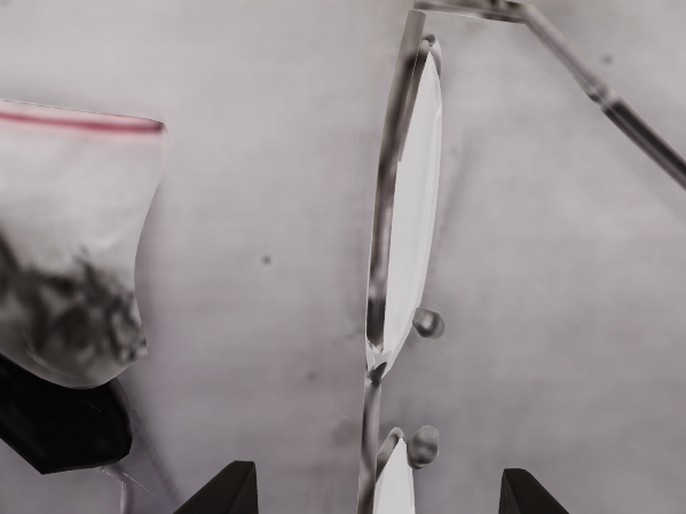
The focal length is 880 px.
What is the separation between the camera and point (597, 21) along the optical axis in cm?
14.9

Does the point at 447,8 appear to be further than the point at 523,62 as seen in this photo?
No

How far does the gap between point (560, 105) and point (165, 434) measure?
0.322ft

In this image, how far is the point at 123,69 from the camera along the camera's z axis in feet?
0.51

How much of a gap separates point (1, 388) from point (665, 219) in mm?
125

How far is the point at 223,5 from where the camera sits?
152 millimetres

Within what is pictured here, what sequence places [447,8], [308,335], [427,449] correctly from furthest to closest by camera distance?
1. [308,335]
2. [427,449]
3. [447,8]

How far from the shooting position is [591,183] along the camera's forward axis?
0.16 m

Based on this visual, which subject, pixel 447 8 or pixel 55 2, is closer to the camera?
pixel 447 8

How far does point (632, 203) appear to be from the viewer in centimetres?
15.7

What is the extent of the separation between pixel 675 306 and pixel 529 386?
0.03 m

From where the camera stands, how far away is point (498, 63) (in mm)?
152

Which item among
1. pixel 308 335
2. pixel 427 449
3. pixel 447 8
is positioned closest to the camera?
pixel 447 8

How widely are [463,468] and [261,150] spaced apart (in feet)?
0.24

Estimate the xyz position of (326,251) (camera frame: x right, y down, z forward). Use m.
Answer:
(-0.003, -0.001, 0.163)

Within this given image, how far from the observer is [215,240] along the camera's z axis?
164mm

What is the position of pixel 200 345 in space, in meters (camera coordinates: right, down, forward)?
(-0.027, 0.017, 0.170)

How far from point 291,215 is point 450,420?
51 millimetres

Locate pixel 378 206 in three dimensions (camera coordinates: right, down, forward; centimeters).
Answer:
(0.5, -0.7, 11.9)

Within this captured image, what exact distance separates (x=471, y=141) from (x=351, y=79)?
0.02 metres

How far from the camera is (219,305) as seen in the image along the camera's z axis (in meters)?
0.17

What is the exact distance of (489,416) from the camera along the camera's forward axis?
170mm
